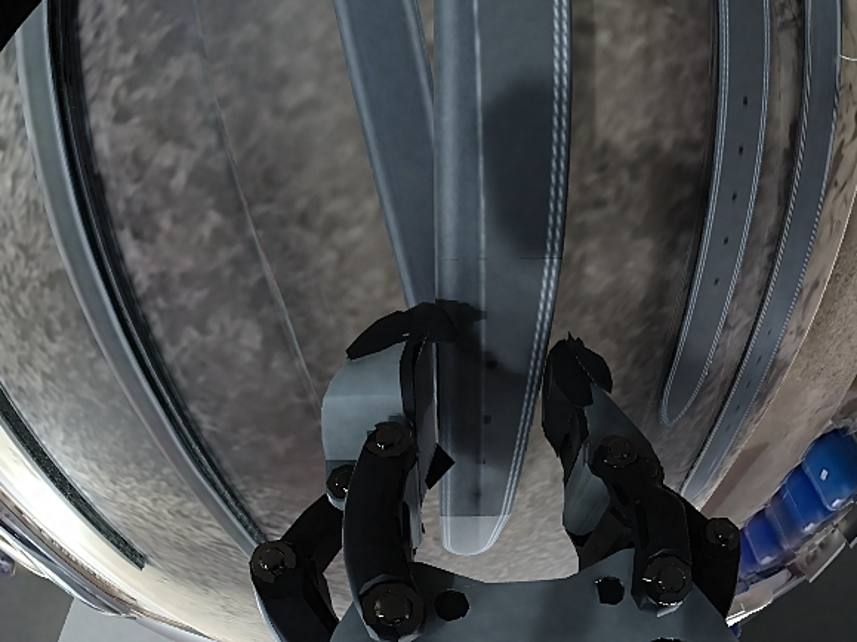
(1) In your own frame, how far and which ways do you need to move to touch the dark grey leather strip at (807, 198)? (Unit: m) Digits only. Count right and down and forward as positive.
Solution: +0.200, -0.043, +0.076
